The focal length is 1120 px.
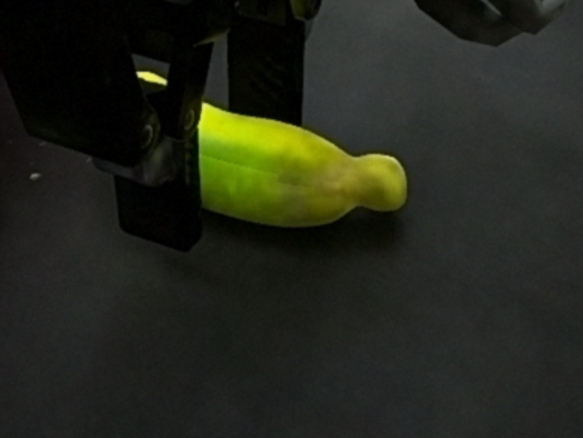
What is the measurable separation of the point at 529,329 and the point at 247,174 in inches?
3.37

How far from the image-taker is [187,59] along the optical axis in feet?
0.838

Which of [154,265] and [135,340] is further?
[154,265]

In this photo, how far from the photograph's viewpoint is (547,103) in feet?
1.219

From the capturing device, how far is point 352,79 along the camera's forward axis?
0.383 metres

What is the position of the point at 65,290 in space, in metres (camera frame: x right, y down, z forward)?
(-0.059, 0.019, 0.303)

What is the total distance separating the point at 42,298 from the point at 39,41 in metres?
0.095

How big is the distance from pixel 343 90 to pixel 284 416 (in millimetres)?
142

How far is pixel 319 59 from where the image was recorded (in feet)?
1.291

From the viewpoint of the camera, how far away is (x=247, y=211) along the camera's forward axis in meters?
0.311

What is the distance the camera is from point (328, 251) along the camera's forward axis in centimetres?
31.4

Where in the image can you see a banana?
[241,171]

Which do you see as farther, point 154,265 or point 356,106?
point 356,106

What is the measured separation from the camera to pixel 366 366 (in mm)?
281

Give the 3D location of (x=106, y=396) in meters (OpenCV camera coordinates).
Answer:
(-0.043, 0.042, 0.275)

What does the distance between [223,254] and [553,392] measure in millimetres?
98

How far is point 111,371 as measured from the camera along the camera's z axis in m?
0.281

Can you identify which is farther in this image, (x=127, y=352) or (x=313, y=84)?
(x=313, y=84)
